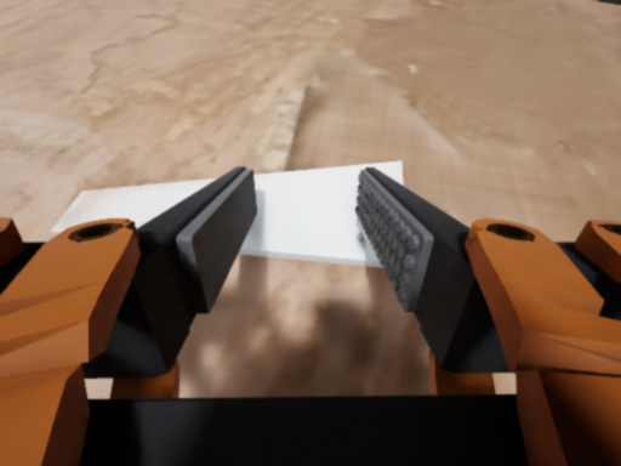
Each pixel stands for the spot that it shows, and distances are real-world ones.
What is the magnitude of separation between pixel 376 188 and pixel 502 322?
0.061m

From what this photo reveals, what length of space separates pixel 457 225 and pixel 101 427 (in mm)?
59

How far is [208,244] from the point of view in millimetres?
55

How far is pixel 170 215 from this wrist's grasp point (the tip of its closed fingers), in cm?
6.4

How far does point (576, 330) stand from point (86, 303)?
0.143ft

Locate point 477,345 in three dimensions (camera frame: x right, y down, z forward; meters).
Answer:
(0.029, 0.019, 0.042)

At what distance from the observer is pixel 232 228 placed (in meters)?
0.073

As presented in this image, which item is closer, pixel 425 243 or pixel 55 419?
pixel 55 419

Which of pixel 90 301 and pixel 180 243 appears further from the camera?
pixel 180 243

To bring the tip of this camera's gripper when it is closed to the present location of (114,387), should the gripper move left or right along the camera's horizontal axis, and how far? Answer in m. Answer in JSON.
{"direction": "left", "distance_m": 0.032}

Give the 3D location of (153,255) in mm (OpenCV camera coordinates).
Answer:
(-26, 4, 40)

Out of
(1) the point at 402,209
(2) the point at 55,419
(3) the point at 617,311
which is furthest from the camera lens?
(1) the point at 402,209

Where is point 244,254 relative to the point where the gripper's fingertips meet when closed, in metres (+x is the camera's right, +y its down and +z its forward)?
(-0.028, 0.028, 0.000)

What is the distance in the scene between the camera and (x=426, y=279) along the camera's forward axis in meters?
0.051

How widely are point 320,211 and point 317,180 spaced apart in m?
0.019

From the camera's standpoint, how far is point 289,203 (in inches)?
4.60

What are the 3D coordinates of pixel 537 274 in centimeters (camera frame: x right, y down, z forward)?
(2.6, 0.5, 2.8)

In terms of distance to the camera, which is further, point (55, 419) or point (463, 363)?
point (463, 363)

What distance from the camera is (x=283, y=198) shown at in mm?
118

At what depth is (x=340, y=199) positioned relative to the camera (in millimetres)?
119

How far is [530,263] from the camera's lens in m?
0.030

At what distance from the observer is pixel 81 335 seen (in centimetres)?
2.0

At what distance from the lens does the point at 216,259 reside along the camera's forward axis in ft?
0.198

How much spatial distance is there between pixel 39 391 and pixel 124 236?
24 mm

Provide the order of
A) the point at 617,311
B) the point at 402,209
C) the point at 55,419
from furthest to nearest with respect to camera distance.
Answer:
the point at 402,209, the point at 617,311, the point at 55,419
